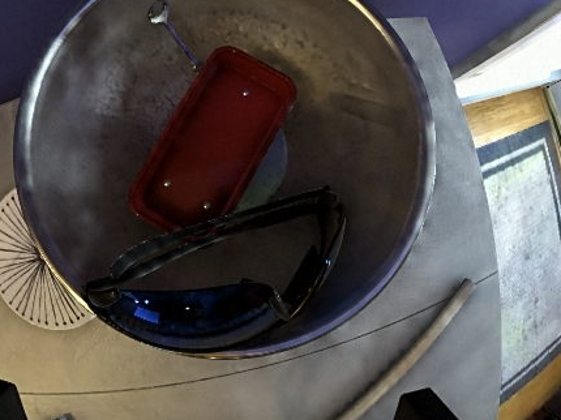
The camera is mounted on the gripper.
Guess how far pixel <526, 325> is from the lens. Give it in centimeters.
Close to 115.4 centimeters.
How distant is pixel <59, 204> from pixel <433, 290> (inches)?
Straight line: 9.8 inches.
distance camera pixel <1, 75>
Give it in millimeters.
That's 182 millimeters.
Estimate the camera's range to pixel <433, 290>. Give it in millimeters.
Pixel <433, 290> sits about 232 millimeters away.
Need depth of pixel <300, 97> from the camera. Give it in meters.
Looks like 0.205 meters.
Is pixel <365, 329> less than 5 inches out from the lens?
No
